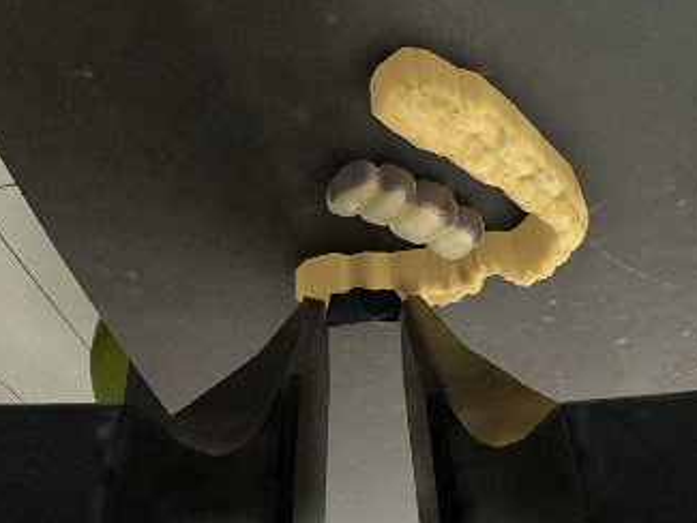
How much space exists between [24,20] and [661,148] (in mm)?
126

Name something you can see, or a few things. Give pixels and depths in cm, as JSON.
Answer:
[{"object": "black articulating paper strip", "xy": [382, 305], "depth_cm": 14.4}, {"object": "yellow dental arch model", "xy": [492, 127], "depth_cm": 10.8}, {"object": "dental bridge", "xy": [425, 223], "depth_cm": 13.1}]

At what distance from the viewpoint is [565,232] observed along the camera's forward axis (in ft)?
0.416

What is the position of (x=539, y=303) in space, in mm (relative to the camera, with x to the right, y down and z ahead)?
(52, 11, 172)

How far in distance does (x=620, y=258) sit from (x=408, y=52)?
86 mm

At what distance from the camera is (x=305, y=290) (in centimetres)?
14.7

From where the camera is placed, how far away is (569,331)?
185 millimetres

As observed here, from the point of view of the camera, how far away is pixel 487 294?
168 millimetres

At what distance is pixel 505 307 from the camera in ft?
0.568

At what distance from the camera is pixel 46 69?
0.347 feet

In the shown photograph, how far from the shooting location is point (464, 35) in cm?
10.5

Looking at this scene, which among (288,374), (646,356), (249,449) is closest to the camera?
(249,449)

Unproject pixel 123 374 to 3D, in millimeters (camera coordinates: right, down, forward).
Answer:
(-288, 142, 793)

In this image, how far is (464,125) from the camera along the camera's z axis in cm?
10.6

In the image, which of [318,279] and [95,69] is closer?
[95,69]

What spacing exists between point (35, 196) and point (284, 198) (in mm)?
55

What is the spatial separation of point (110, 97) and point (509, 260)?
8.9 cm

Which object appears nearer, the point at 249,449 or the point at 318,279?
the point at 249,449
